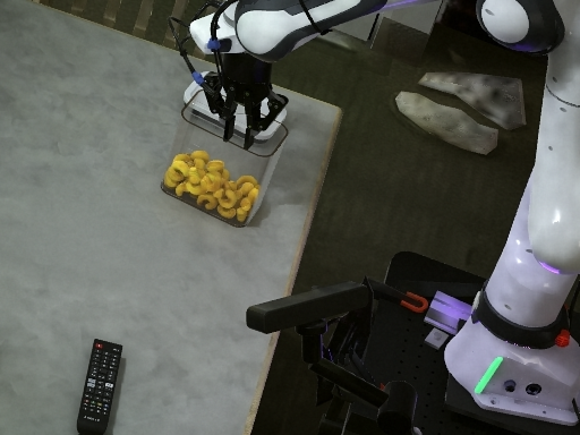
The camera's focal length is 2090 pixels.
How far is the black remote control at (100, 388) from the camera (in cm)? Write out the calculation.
Real size: about 4.2 cm
Opposite edges: (83, 385), (114, 391)
Size in the image = sqrt((114 - 83)^2 + (391 - 385)^2) = 32 px
Distance = focal length * real size / size in the image = 2090 * 4.2 / 32 = 274.3 cm
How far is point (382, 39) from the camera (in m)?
5.050
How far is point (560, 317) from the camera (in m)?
3.002
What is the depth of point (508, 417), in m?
3.017
